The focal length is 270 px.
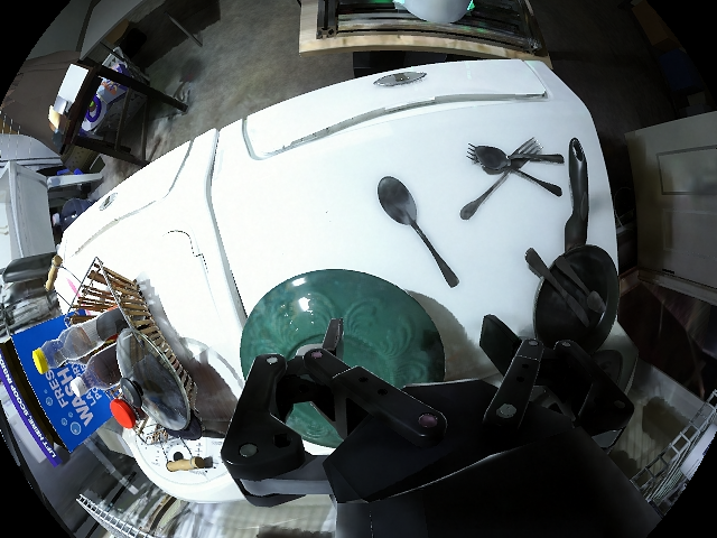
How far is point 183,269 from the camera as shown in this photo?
1.239 feet

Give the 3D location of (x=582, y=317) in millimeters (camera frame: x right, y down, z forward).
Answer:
(388, 85, 353)

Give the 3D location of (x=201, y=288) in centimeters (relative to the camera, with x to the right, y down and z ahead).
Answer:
(-25.2, 3.1, 38.3)

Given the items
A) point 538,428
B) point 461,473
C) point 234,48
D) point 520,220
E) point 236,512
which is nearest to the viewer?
point 461,473

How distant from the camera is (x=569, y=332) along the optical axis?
1.205ft

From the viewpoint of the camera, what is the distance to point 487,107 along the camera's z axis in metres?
0.327

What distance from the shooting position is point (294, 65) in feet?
3.712

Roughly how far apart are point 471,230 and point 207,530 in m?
1.023

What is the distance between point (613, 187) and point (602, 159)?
4.785ft

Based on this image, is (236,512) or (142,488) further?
(142,488)

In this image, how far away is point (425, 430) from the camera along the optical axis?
0.061 metres

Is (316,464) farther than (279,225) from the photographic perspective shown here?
No

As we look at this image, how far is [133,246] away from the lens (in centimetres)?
38.6

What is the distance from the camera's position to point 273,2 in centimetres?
103.9

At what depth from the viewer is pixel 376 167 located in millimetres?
350

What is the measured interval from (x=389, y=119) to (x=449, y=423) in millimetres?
398

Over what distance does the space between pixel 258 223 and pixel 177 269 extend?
166mm
